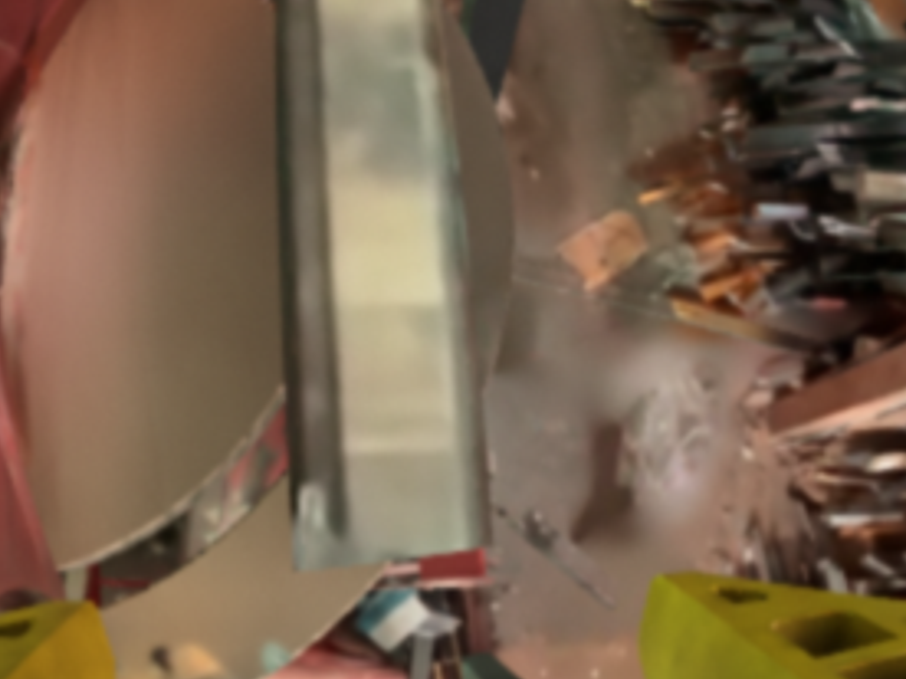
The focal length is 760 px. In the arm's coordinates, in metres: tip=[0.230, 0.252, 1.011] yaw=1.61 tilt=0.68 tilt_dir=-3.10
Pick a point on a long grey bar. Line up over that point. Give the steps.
Long grey bar: at (418, 355)
Where the gripper would land: (372, 557)
Gap right in the picture: about 0.010 m
Gap up in the picture: about 0.045 m
Picture right, in the arm's axes = (cos(yaw), sin(yaw)) = (cos(1.61), sin(1.61)) = (-0.039, 0.999)
Picture up, in the arm's axes = (-sin(yaw), cos(yaw)) = (-0.999, -0.039)
Move = gap right * picture right + gap up * picture up = 0.010 * (-0.039, 0.999) + 0.045 * (-0.999, -0.039) = (-0.045, 0.008) m
Goal = tip + move = (0.230, 0.252) + (-0.045, 0.008) = (0.185, 0.260) m
Length of the move = sqrt((-0.045)^2 + 0.008^2) = 0.046 m
Lined up to begin with (within 0.02 m)? 0.046 >= 0.02, so no
